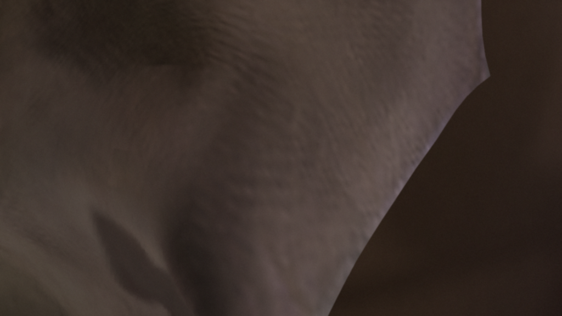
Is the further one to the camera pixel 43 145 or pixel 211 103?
pixel 43 145

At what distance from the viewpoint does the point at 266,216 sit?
13.3 centimetres

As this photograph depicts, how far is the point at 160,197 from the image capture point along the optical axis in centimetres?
15.0

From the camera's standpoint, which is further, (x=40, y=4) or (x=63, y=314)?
(x=63, y=314)

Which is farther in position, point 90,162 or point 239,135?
point 90,162

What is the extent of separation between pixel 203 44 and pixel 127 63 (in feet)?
0.128

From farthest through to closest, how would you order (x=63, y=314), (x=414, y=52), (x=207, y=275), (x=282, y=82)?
(x=63, y=314), (x=414, y=52), (x=282, y=82), (x=207, y=275)

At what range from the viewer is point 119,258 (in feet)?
0.668

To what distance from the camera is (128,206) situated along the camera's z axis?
0.170 meters

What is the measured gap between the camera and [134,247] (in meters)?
0.184

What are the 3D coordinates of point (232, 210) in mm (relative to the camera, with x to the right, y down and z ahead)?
(-11, 12, 134)

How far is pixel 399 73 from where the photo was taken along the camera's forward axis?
17.8 cm

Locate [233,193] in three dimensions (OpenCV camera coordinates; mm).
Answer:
(-11, 8, 137)

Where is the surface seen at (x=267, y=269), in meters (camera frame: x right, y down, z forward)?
(-0.003, 0.023, 0.125)

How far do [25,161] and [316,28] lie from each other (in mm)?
120

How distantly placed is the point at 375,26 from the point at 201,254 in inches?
3.66

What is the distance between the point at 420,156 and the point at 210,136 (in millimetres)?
60

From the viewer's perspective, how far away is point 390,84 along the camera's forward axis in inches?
6.88

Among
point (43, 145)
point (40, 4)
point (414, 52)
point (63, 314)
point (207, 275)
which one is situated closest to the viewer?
point (207, 275)

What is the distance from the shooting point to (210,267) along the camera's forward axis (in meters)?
0.128

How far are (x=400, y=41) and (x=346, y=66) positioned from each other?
0.025 metres

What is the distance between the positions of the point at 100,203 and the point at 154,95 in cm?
4.1

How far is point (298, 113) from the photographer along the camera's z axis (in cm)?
15.2
